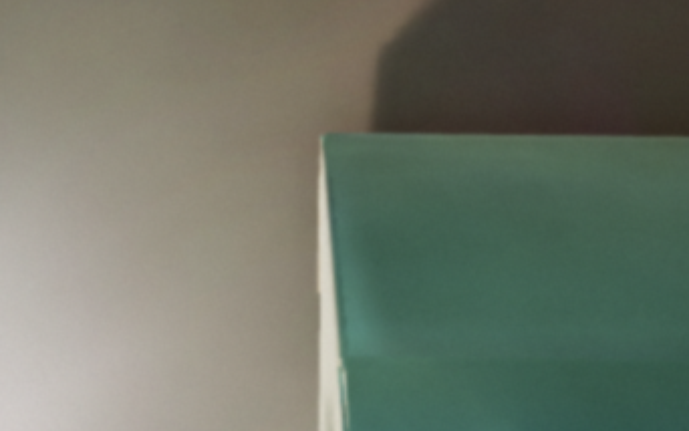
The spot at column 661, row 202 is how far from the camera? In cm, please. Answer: From the viewpoint of this photo, the spot at column 661, row 202 is 14.4 centimetres away.
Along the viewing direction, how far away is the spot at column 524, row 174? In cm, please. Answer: The spot at column 524, row 174 appears at a camera distance of 15.9 centimetres.
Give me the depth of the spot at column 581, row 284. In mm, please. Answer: The spot at column 581, row 284 appears at a camera distance of 110 millimetres.
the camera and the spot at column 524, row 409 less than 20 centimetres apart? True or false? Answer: true
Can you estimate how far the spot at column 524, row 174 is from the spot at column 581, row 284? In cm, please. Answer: The vector from the spot at column 581, row 284 to the spot at column 524, row 174 has a length of 5.2 centimetres.
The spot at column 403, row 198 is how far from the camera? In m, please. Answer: The depth of the spot at column 403, row 198 is 0.143 metres.
